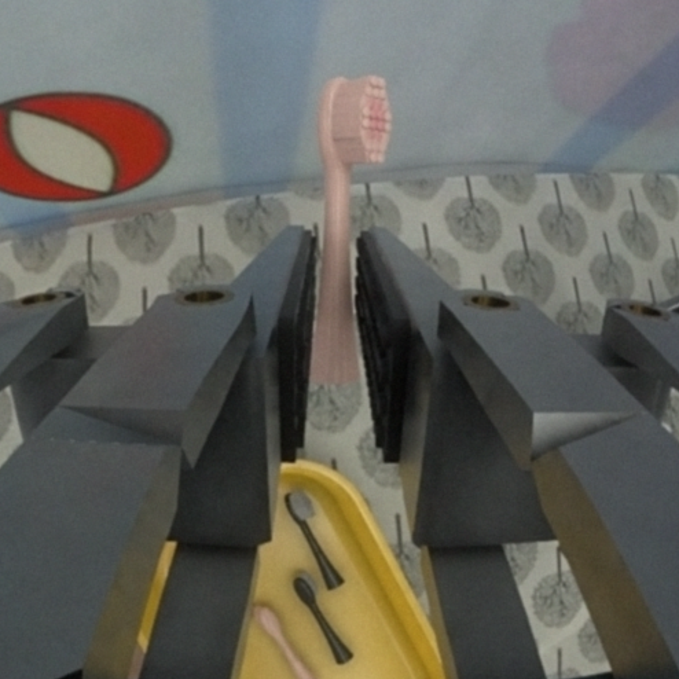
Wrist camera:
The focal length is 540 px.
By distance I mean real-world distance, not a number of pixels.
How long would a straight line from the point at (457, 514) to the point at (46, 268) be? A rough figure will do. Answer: about 41 cm
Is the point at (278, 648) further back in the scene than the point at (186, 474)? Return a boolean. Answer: true
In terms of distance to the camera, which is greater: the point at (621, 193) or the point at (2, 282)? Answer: the point at (621, 193)
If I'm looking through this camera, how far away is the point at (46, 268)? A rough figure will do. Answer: about 38 cm
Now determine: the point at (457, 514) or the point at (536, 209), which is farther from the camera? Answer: the point at (536, 209)
